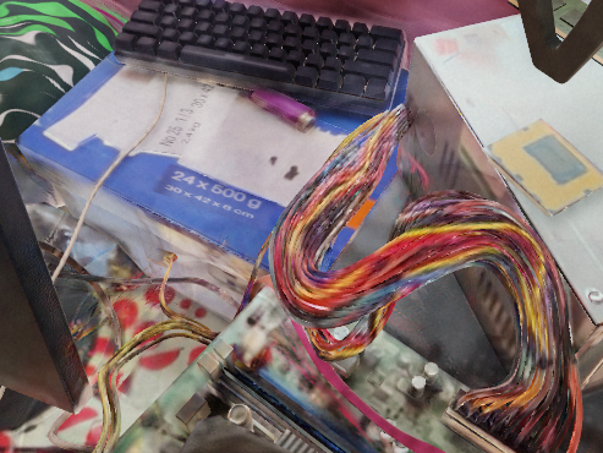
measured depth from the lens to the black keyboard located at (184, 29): 0.70 metres
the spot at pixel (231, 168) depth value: 0.63 metres
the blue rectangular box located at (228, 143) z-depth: 0.64 metres
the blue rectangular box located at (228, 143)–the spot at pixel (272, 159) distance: 0.05 metres
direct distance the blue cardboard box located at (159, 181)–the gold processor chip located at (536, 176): 0.44 metres
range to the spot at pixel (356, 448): 0.26 metres
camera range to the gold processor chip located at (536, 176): 0.24 metres
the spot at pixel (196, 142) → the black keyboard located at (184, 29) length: 0.13 metres
